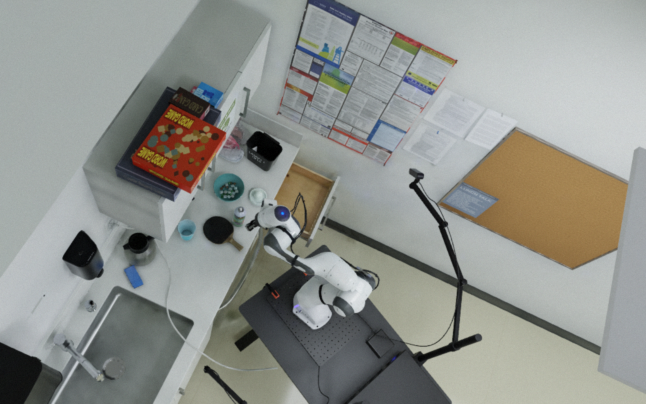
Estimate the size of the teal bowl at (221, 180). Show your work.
True span ~ 16.3 cm
Endpoints: (218, 198), (239, 177)
Apparent span = sqrt((239 - 218)**2 + (198 - 177)**2) = 30 px
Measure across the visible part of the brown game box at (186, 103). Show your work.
True span ~ 14.3 cm
Endpoints: (172, 95), (206, 114)
Apparent span = sqrt((206 - 172)**2 + (114 - 95)**2) = 39 px
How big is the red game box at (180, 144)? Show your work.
True span ~ 27.3 cm
Endpoints: (160, 177), (198, 117)
Apparent span = sqrt((198 - 160)**2 + (177 - 117)**2) = 71 px
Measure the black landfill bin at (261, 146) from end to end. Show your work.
True span ~ 19.8 cm
Endpoints: (247, 139), (276, 160)
Apparent span = sqrt((276 - 247)**2 + (160 - 139)**2) = 36 px
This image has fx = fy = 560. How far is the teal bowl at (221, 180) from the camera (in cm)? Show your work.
Distance = focal length * true span / apparent span = 560 * 16.3 / 30 = 304.3 cm
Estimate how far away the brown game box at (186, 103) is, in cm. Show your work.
Distance = focal length * true span / apparent span = 560 * 14.3 / 39 = 205.3 cm
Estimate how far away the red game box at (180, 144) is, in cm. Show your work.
Distance = focal length * true span / apparent span = 560 * 27.3 / 71 = 215.3 cm
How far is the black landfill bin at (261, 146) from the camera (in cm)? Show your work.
Distance = focal length * true span / apparent span = 560 * 19.8 / 36 = 308.0 cm
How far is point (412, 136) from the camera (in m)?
2.871
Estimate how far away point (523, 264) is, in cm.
354.5
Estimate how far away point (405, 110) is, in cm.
271.5
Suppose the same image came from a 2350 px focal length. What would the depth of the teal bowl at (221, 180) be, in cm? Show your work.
Distance = focal length * true span / apparent span = 2350 * 16.3 / 30 = 1276.8 cm
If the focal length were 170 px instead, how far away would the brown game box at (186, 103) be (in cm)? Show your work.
Distance = focal length * true span / apparent span = 170 * 14.3 / 39 = 62.3 cm
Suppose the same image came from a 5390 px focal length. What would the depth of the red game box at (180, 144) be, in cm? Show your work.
Distance = focal length * true span / apparent span = 5390 * 27.3 / 71 = 2072.5 cm
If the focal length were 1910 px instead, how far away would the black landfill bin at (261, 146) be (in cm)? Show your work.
Distance = focal length * true span / apparent span = 1910 * 19.8 / 36 = 1050.5 cm
